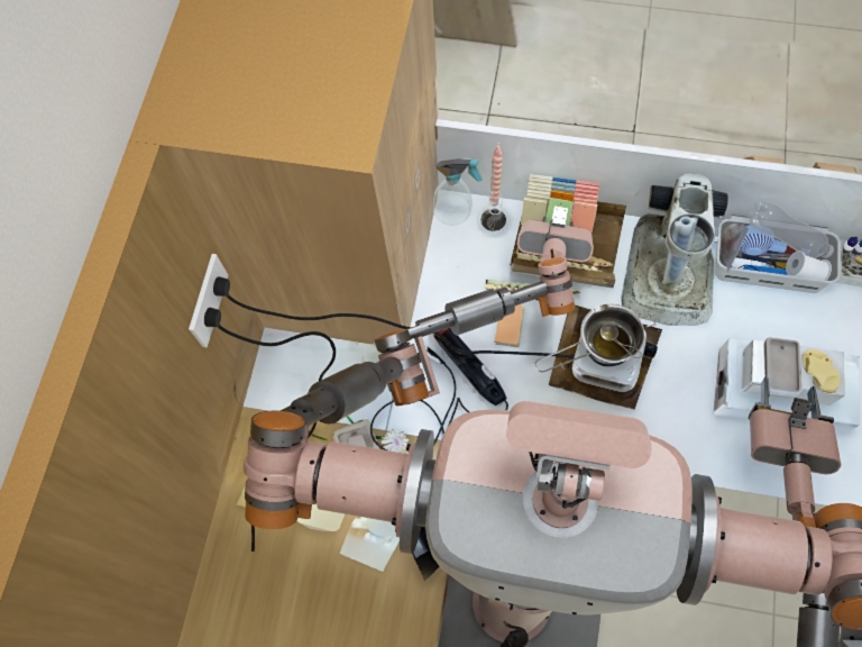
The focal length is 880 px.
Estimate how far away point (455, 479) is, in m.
1.094
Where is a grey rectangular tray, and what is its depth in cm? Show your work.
Position in the image: (786, 373)
Endpoints: (781, 338), (784, 395)
Apparent size = √((784 - 781)² + (395 - 338)²) = 57 px
Real size ≈ 11.3 cm
Distance from the camera = focal length × real size / apparent size = 880 × 11.3 / 57 = 174.5 cm
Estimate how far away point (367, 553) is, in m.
1.731
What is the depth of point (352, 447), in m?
1.191
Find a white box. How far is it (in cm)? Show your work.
Position in the image: (735, 402)
Endpoints: (735, 417), (742, 340)
Apparent size = √((742 - 735)² + (417 - 340)²) = 77 px
Real size ≈ 15.7 cm
Distance from the camera = focal length × real size / apparent size = 880 × 15.7 / 77 = 179.4 cm
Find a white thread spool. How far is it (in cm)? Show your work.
Position in the image: (800, 261)
Endpoints: (788, 261), (830, 271)
Apparent size = √((830 - 788)² + (271 - 261)²) = 43 px
Real size ≈ 8.6 cm
Distance from the camera = focal length × real size / apparent size = 880 × 8.6 / 43 = 176.0 cm
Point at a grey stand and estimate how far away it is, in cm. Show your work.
Position in the image: (691, 303)
Endpoints: (663, 324), (685, 174)
Apparent size = √((685 - 663)² + (324 - 174)²) = 152 px
Real size ≈ 32.1 cm
Distance from the camera = focal length × real size / apparent size = 880 × 32.1 / 152 = 185.8 cm
